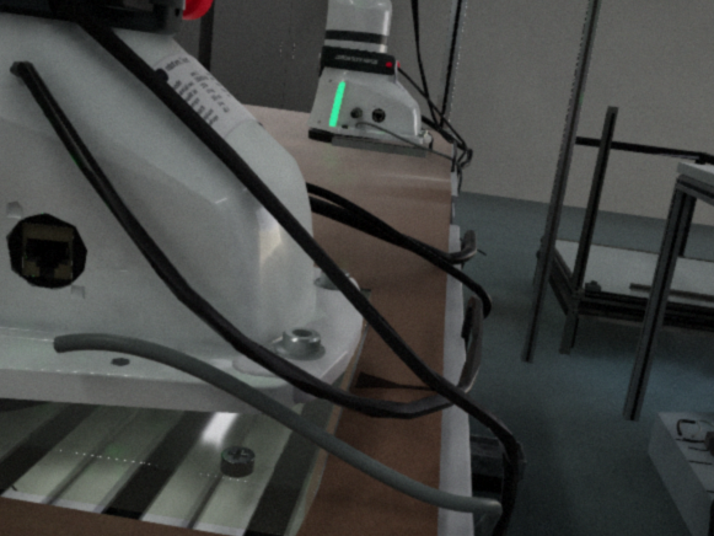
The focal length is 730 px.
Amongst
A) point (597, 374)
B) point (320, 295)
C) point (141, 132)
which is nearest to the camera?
point (141, 132)

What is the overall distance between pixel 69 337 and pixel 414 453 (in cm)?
11.8

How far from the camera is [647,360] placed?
6.701 feet

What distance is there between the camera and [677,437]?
1.76 m

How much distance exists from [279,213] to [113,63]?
0.07 m

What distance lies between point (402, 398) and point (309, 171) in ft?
2.04

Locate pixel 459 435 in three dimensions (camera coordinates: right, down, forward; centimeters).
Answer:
(3.9, 6.5, 28.0)

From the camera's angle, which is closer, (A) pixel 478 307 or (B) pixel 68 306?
(B) pixel 68 306

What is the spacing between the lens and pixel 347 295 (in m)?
0.23

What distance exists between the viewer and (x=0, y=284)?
224 mm

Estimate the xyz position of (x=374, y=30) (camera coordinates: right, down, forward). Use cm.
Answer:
(2.9, -39.9, 121.5)

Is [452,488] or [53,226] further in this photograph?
[452,488]

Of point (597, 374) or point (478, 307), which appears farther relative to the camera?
point (597, 374)

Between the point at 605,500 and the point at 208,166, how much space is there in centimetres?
165.3

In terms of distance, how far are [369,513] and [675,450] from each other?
5.670ft

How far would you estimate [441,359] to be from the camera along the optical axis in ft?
1.10

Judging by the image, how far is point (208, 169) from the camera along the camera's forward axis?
0.23m

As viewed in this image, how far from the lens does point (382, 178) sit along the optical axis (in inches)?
34.73

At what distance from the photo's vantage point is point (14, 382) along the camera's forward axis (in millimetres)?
208

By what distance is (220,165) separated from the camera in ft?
0.75

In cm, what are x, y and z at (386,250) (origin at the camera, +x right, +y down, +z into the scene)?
(2.2, -1.3, 53.4)

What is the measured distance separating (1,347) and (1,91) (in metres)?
0.07

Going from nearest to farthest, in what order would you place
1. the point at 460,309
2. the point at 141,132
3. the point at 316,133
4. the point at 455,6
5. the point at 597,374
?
the point at 141,132 < the point at 460,309 < the point at 316,133 < the point at 455,6 < the point at 597,374
